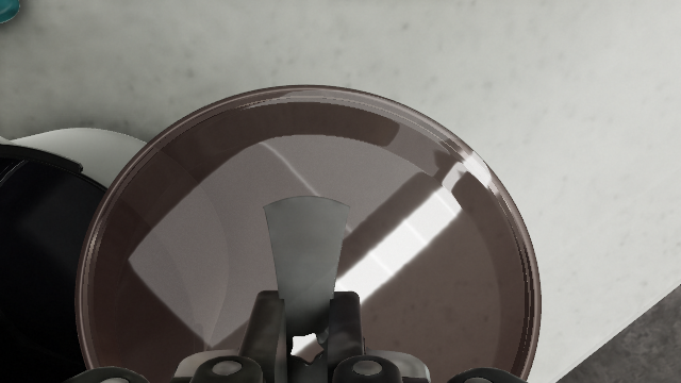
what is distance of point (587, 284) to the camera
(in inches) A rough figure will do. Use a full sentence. From the viewpoint of this photo, point (587, 284) is 12 in away.
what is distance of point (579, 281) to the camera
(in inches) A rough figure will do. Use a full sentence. From the viewpoint of this photo, point (579, 281) is 12 in away.
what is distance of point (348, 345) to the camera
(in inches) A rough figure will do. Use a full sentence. From the viewpoint of this photo, point (348, 345) is 6 in away.
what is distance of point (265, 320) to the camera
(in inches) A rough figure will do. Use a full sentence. From the viewpoint of this photo, point (265, 320) is 6 in away.
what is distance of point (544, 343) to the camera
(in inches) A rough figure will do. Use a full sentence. From the viewpoint of this photo, point (544, 343) is 12 in away.
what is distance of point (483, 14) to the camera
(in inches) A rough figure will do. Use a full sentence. From the viewpoint of this photo, point (483, 14) is 11 in away.
